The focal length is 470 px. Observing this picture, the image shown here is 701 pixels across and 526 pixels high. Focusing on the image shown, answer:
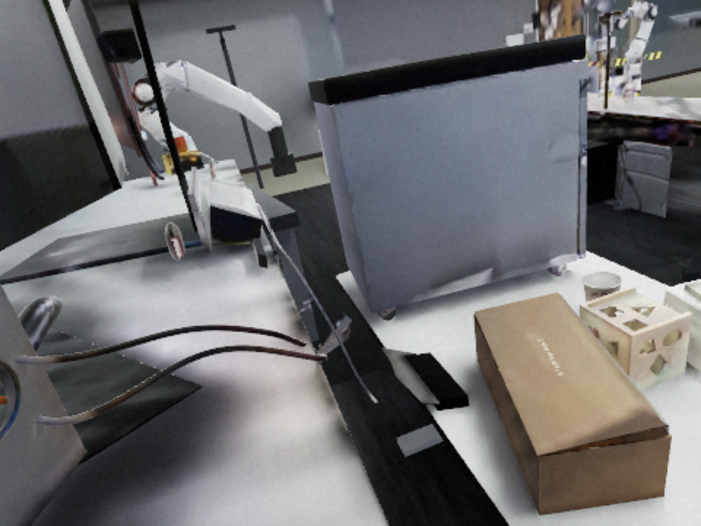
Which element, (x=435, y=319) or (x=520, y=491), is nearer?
(x=520, y=491)

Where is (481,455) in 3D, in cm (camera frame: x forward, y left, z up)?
(83.9, -24.1, -34.8)

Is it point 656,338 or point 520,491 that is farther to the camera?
point 656,338

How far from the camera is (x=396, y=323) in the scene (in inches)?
51.39

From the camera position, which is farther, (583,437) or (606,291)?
(606,291)

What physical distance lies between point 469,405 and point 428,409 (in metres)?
0.085

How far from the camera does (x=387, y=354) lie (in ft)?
3.704

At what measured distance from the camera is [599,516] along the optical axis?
0.688m

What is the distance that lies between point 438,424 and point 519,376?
0.205 meters

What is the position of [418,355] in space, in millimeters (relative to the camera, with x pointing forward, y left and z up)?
(1102, -166, -219)

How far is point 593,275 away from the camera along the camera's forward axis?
1.135 meters

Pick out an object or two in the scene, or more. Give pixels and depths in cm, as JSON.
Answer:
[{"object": "cardboard box", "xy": [606, 420], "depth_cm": 67.6}]

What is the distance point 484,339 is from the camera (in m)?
0.958

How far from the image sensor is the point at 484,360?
0.993 m

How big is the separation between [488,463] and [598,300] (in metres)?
0.418

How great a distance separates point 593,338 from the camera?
0.845 meters

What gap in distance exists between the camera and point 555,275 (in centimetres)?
135.9

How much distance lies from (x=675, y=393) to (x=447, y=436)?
449 millimetres
